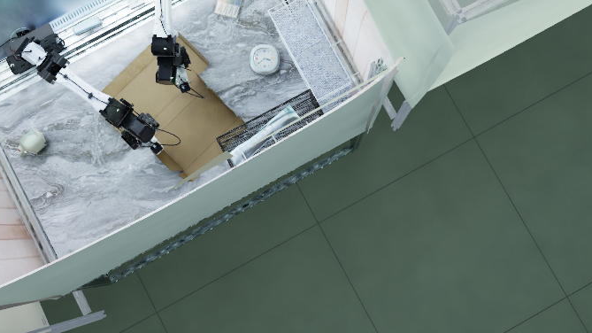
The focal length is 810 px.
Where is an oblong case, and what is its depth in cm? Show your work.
Pixel: (96, 20)
Endpoints: (73, 32), (101, 19)
Span in pixels = √((101 - 73)² + (32 - 19)²) = 31 px
Actual span ≈ 10.7 cm
Distance from the camera = focal length · actual span / span in pixels = 810 · 10.7 / 31 = 279.6 cm
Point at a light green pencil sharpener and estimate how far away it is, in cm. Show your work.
Pixel: (29, 144)
Endpoints: (21, 152), (42, 134)
Span in pixels = √((42 - 21)² + (152 - 134)²) = 28 px
Actual span ≈ 9.4 cm
Distance from the camera = focal length · actual span / span in pixels = 810 · 9.4 / 28 = 271.9 cm
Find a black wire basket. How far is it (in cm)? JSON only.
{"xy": [299, 104], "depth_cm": 261.2}
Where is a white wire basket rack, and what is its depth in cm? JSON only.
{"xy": [349, 84], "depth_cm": 248.9}
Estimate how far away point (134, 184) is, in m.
2.83
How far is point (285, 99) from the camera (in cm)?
287.3
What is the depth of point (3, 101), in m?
2.88
